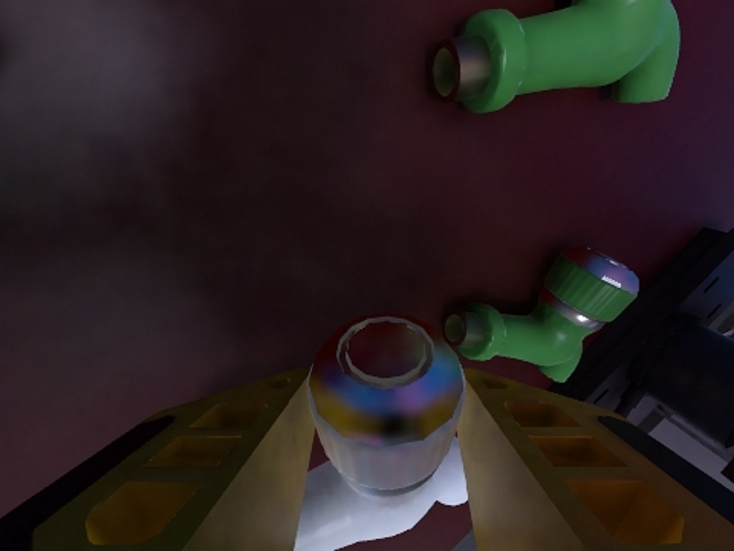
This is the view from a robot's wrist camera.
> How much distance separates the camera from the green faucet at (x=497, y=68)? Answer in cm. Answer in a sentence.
It's about 9.8 cm away.
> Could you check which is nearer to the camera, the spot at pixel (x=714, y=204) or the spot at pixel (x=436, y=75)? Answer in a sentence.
The closer one is the spot at pixel (x=436, y=75).
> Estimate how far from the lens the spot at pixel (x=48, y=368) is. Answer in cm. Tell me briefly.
About 11.7 cm.
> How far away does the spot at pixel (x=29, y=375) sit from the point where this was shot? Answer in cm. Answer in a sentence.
I'd say 11.6 cm.
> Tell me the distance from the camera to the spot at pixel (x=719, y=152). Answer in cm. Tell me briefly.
Estimated at 19.8 cm.
